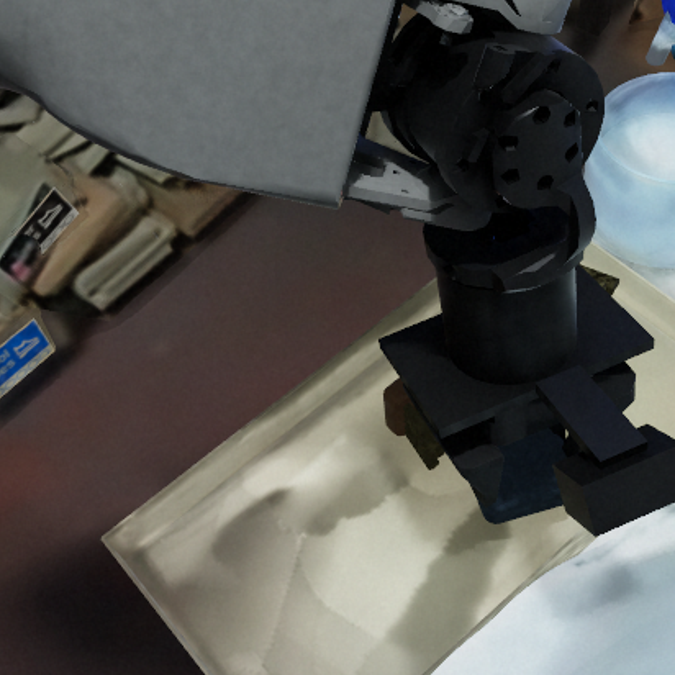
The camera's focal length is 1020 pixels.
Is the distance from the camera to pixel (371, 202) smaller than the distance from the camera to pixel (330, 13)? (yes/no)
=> No
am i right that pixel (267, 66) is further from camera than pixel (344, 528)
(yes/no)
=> No
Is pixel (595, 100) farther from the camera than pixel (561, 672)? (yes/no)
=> No
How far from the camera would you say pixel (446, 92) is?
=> 13.9 in
